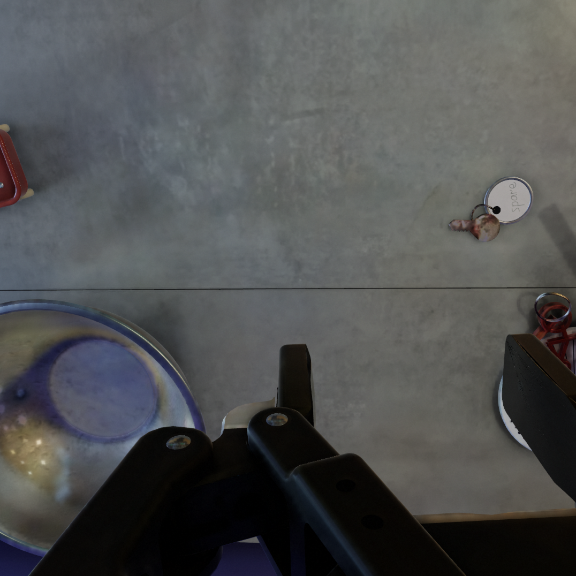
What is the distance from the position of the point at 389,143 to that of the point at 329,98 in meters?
0.049

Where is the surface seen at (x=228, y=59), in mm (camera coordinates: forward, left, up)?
(405, 38, 144)

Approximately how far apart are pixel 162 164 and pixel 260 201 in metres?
0.071

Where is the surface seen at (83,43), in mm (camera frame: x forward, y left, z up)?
(410, 130, 156)

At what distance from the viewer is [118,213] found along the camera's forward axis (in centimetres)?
44.3

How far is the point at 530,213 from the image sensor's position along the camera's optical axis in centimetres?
41.7

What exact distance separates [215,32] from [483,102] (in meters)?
0.174

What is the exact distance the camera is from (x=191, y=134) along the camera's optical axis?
0.422 metres

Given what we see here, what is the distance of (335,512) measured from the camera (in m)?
0.087

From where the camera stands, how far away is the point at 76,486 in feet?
1.596

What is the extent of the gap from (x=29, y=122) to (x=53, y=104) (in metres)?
0.022

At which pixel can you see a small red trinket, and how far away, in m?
[544, 327], 0.427 m

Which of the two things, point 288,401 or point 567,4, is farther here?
point 567,4

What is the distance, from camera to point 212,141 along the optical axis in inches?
16.61

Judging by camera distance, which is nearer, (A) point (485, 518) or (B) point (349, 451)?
(A) point (485, 518)

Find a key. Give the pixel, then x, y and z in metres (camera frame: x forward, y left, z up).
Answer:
[518,199], at (0.413, -0.151, 0.058)

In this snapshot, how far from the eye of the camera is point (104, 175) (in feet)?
1.428

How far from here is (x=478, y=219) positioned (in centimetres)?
41.9

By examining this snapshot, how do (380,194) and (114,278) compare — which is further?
(114,278)
